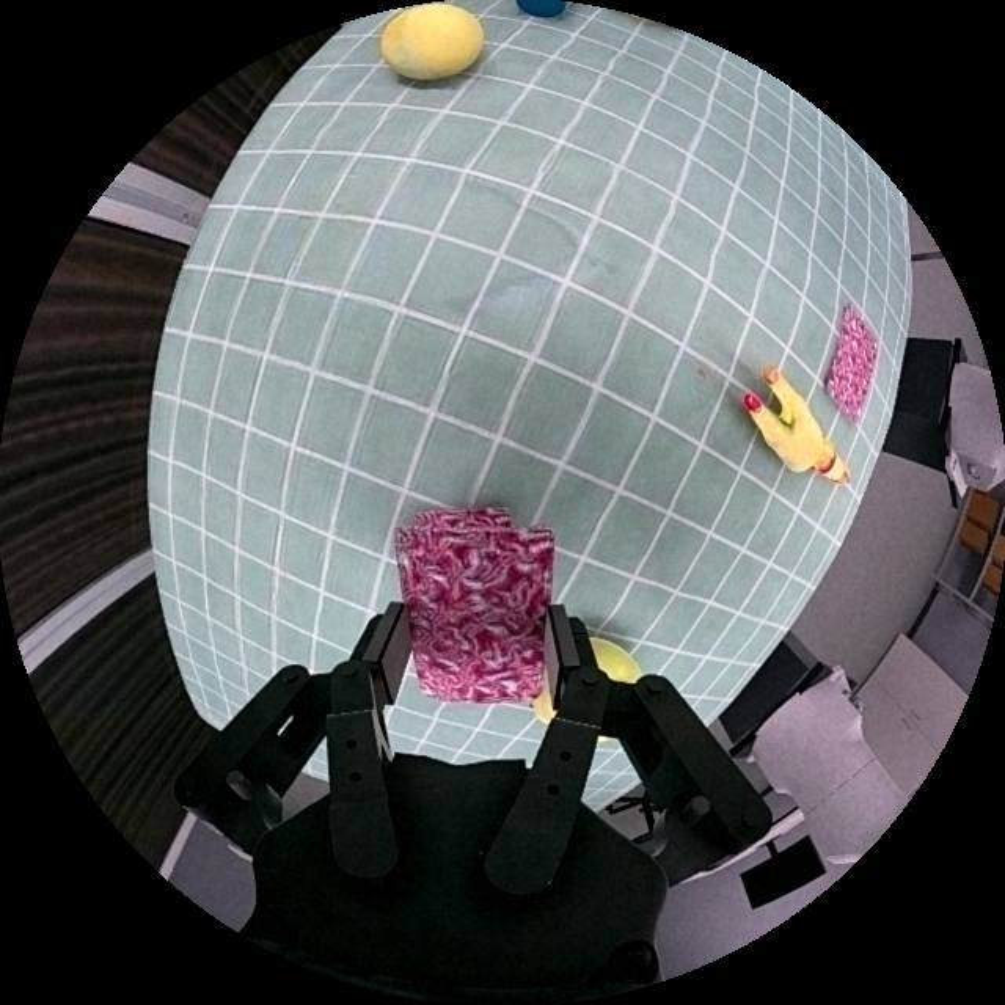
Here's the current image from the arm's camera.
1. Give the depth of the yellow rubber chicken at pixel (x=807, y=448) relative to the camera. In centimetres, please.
That's 15.7 cm.
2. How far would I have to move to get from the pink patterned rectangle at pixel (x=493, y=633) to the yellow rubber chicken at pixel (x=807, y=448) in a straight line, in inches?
Close to 8.4 in.
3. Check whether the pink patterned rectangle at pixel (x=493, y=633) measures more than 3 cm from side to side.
Yes
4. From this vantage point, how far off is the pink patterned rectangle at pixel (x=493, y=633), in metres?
Roughly 0.127 m.
